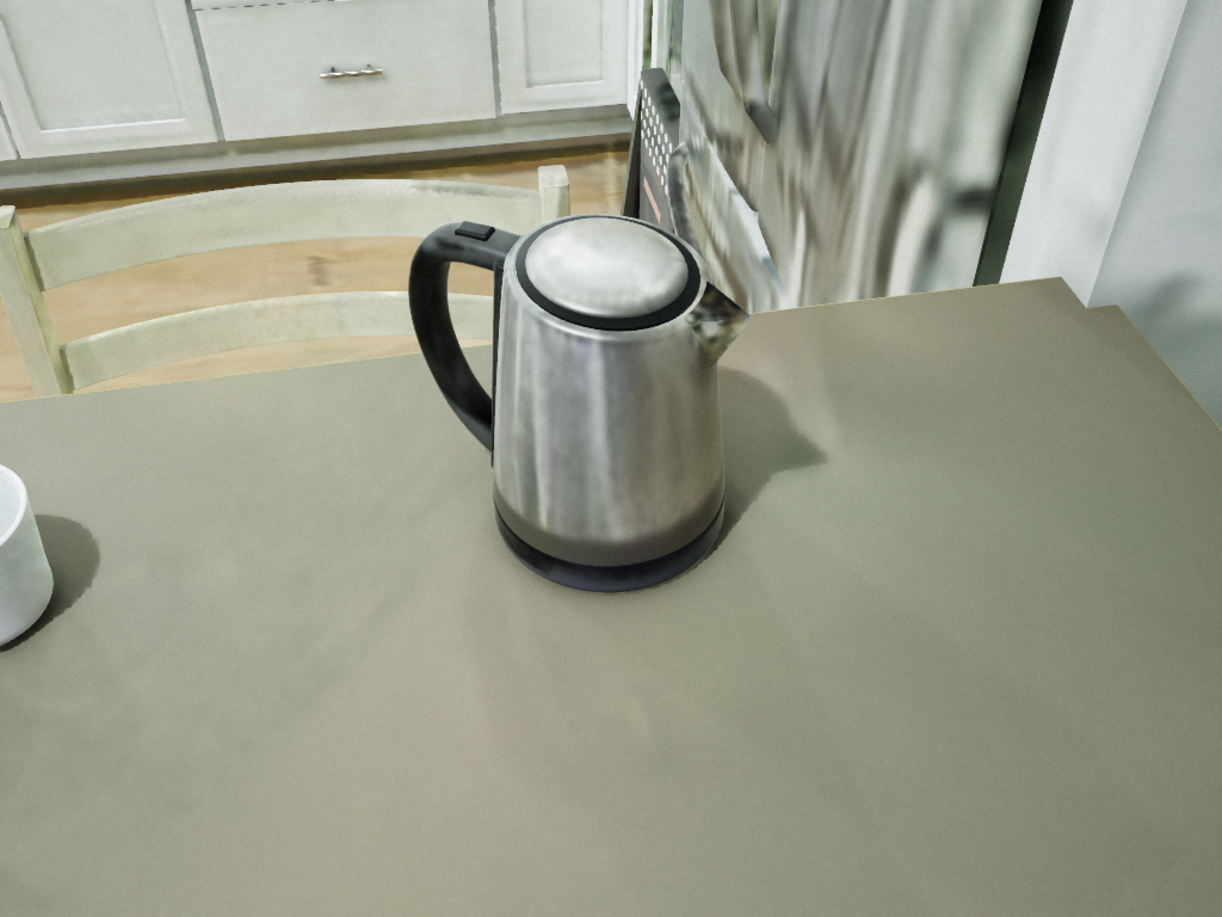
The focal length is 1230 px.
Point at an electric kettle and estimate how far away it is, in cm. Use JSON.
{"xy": [610, 426], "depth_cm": 63.4}
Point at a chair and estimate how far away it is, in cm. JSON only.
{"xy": [98, 357], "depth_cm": 101.6}
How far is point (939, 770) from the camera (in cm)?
62.3
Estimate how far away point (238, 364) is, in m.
2.312
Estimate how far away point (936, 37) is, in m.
0.937
